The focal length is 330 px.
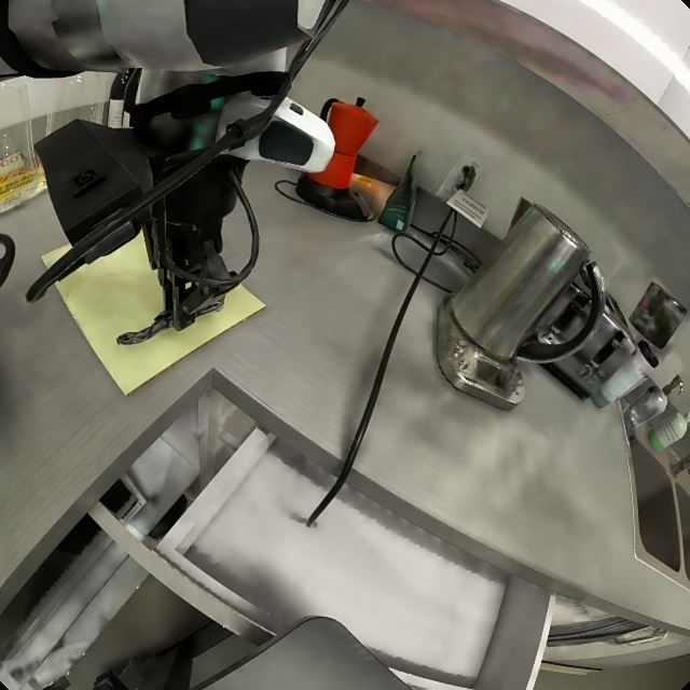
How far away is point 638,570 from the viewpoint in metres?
0.341

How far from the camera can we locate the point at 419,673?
1.029ft

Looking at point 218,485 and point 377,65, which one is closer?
point 218,485

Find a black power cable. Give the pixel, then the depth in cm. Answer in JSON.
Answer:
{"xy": [409, 295], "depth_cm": 45.7}

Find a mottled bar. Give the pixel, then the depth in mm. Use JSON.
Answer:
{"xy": [148, 333], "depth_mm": 258}

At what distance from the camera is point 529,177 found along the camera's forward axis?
0.604m

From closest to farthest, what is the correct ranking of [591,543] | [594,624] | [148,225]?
1. [148,225]
2. [591,543]
3. [594,624]

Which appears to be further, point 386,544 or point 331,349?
point 386,544

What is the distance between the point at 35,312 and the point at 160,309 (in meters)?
0.170

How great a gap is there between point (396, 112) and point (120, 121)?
2.273ft

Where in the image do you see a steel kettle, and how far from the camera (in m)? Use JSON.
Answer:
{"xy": [512, 283], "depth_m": 0.427}

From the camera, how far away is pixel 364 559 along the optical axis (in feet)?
1.394

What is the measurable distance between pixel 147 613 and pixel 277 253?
112.8 cm

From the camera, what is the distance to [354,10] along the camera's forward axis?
51.4 centimetres

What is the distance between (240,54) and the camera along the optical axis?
71mm

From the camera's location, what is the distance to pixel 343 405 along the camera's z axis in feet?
1.214

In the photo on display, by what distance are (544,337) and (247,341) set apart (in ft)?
1.724

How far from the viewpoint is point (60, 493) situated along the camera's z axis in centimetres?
19.0

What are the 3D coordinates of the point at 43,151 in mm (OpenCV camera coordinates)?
(-173, -111, 110)

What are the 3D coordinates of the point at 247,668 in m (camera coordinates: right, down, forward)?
(-0.071, 0.237, 0.153)
